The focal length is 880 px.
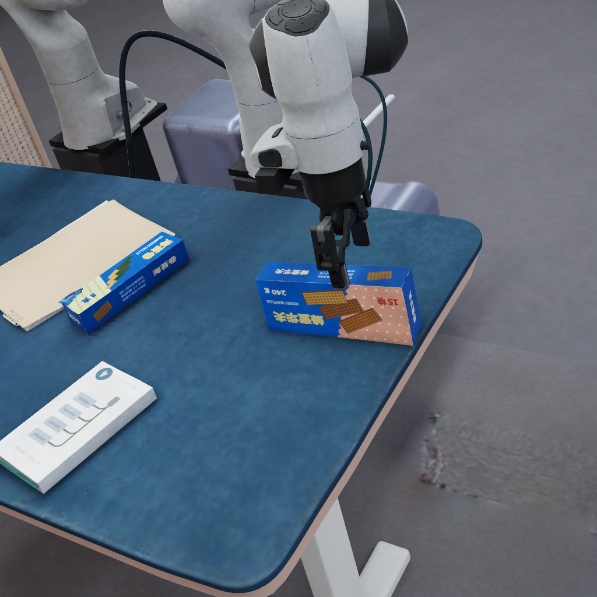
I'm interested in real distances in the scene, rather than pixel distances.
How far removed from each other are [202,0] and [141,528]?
803mm

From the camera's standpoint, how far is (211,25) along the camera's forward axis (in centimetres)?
138.4

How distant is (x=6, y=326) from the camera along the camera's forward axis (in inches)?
54.49

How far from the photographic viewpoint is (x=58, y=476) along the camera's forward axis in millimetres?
1087

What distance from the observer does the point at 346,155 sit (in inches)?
38.76

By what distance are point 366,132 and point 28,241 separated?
0.686 meters

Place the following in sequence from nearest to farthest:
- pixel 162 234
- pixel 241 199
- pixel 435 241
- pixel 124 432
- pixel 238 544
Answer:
pixel 238 544 → pixel 124 432 → pixel 435 241 → pixel 162 234 → pixel 241 199

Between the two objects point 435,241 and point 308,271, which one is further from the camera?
point 435,241

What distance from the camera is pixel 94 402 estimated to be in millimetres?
1163

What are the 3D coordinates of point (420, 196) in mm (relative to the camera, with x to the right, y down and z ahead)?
(290, -242, 2091)

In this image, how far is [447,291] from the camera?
122.8 centimetres

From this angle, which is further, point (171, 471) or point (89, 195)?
point (89, 195)

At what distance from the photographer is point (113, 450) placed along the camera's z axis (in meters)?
1.113

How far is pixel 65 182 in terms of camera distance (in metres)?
1.743

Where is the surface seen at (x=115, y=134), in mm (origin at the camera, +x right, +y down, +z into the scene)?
(-382, -342, 1834)

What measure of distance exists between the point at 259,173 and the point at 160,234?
0.443 metres

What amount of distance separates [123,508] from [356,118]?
527 millimetres
